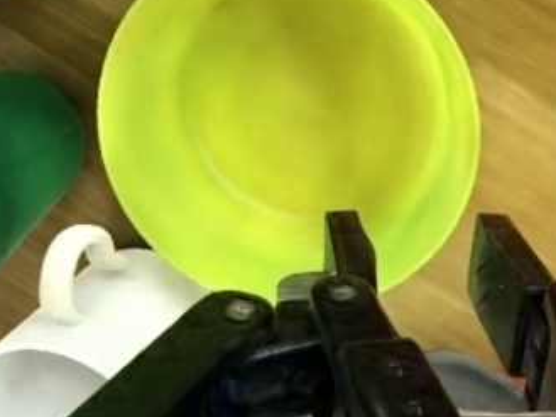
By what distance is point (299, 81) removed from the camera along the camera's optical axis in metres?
0.263

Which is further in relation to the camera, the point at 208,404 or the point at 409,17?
the point at 409,17

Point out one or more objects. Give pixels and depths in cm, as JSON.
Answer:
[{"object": "yellow bowl", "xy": [286, 34], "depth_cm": 25.8}]

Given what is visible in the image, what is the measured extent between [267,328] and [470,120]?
4.57 inches

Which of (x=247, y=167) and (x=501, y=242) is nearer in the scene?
(x=501, y=242)

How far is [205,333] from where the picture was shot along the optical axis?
11.5cm

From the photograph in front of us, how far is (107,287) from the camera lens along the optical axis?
0.883ft

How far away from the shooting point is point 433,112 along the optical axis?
252 mm

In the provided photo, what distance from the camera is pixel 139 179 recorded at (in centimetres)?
25.1

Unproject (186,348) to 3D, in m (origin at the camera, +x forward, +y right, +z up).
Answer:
(0.111, -0.014, -0.022)

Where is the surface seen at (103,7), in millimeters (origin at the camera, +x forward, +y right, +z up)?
(273, -65, 75)

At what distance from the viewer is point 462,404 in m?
0.274

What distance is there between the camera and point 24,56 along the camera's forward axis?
0.946ft

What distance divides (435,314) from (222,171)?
10.3 centimetres

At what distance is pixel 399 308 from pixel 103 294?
116 mm

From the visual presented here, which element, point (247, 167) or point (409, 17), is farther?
point (247, 167)

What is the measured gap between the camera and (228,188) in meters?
0.283

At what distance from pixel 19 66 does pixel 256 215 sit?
0.110 m
